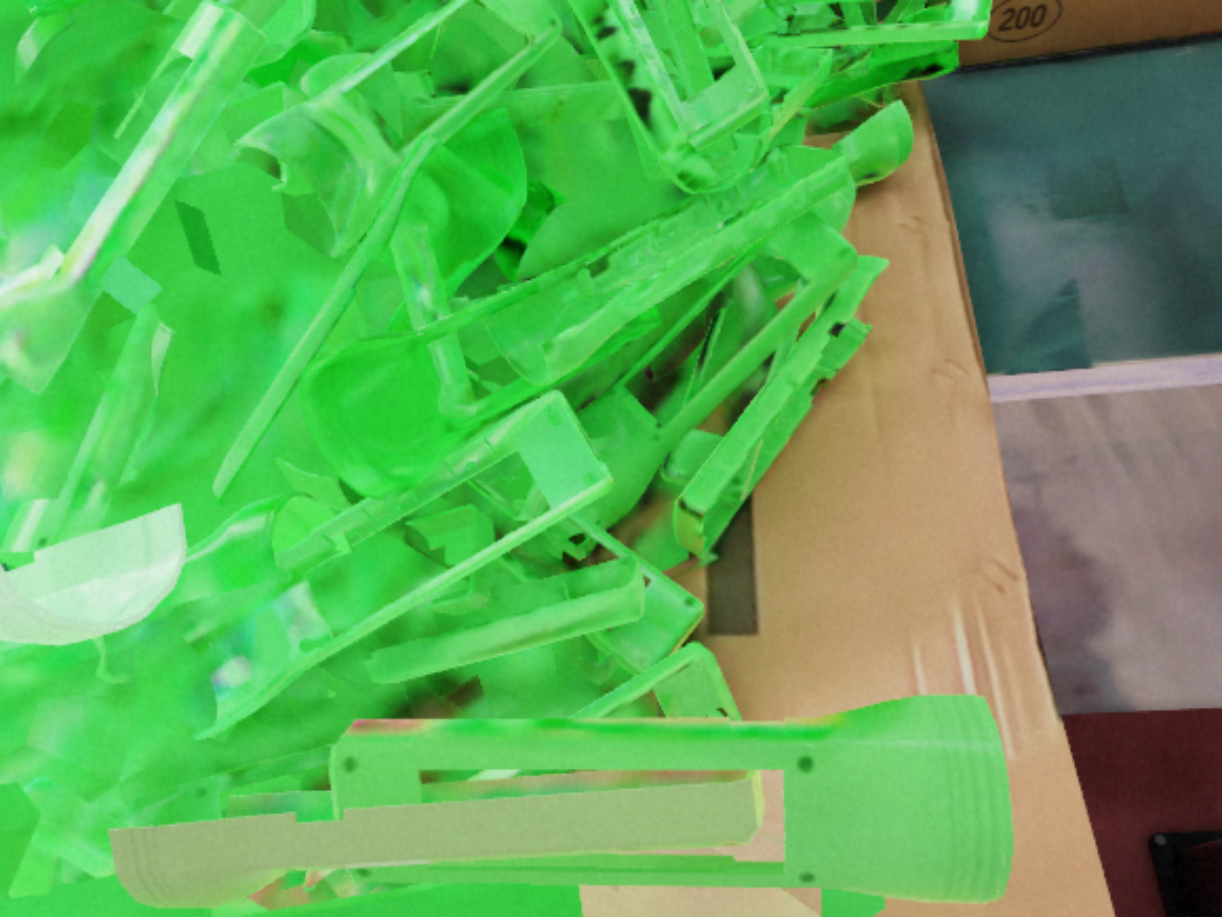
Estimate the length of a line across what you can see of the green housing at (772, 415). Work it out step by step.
True span ≈ 17.3 cm
Endpoints: (678, 542), (889, 260)
Span in the image = √((889 - 678)² + (542 - 260)²) = 352 px
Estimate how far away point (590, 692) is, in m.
0.374
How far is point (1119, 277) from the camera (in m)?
0.531
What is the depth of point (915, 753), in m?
0.212
